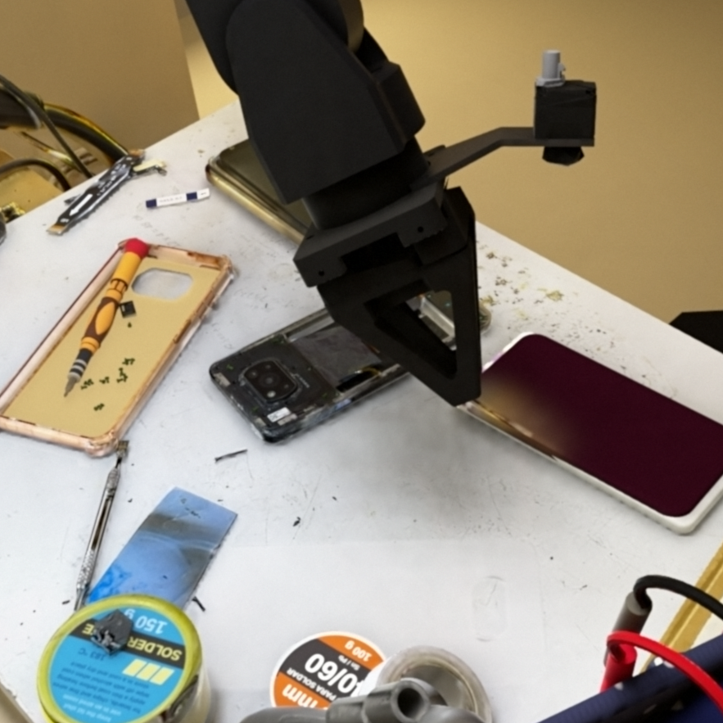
Question: Please determine whether the blue film sheet at x=139, y=566 is closer to the camera than the surface at x=310, y=349. Reply YES or NO.
Answer: YES

Question: Please determine whether the surface at x=372, y=267 is closer to the camera than the surface at x=589, y=504. Reply YES or NO.
Answer: YES

Question: Please determine whether the surface at x=585, y=300 is closer to the camera than the surface at x=36, y=658. Reply YES or NO.
Answer: NO

Question: depth of the maroon phone at x=562, y=408
Answer: 65.6 cm

Question: Let me know the depth of the surface at x=569, y=564.
Answer: 59.5 cm

Question: depth of the surface at x=326, y=514
Answer: 63.2 cm

Question: I'm wondering how far the maroon phone at x=562, y=408 is from the blue film sheet at x=139, y=566.
Answer: 24.5 cm

